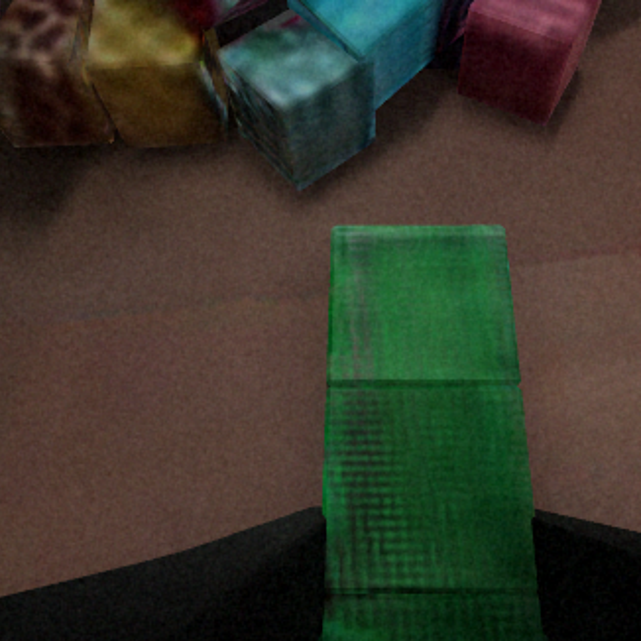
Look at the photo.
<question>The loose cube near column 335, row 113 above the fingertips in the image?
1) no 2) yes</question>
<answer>2</answer>
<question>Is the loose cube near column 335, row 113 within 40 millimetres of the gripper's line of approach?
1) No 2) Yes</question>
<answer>1</answer>
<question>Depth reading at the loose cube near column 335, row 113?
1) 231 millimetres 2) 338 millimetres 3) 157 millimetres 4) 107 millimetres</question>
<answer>4</answer>
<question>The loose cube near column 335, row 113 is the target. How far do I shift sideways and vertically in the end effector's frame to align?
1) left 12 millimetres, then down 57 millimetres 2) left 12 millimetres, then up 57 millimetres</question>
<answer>2</answer>
